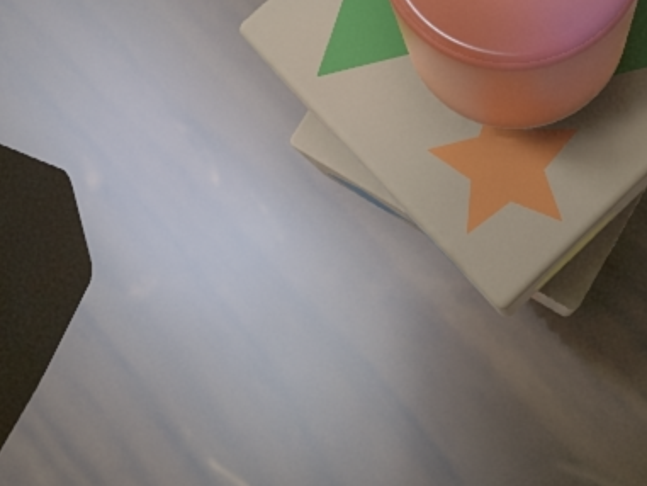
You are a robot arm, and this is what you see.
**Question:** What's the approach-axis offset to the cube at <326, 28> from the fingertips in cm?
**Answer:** 4.0cm more.

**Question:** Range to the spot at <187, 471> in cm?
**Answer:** Its depth is about 15.7cm.

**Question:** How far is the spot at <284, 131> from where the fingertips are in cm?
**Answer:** About 8.9cm from the spot at <284, 131>.

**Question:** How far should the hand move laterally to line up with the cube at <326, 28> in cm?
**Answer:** Maybe 1.7cm left.

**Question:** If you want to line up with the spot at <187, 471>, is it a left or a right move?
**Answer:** The spot at <187, 471>? left.

